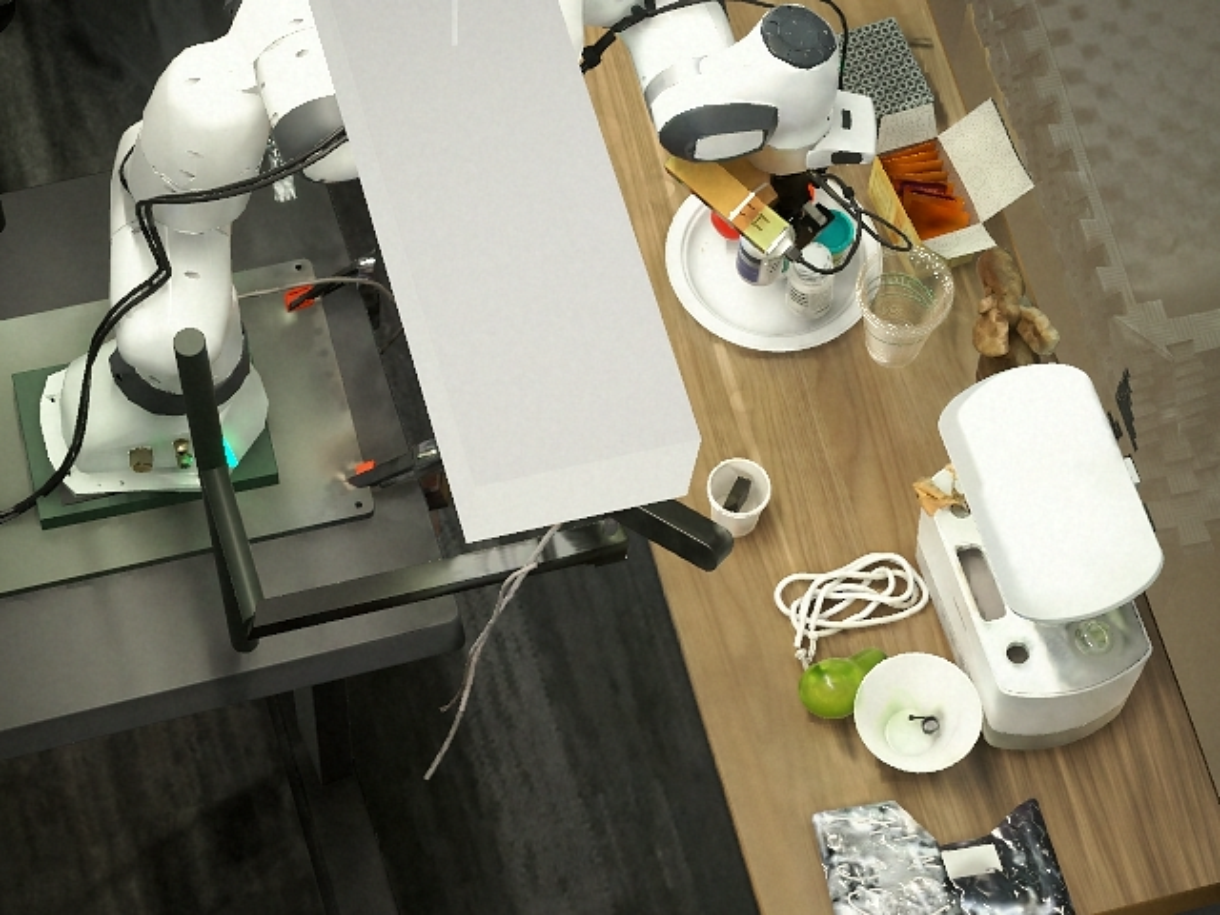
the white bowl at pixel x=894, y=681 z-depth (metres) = 3.7
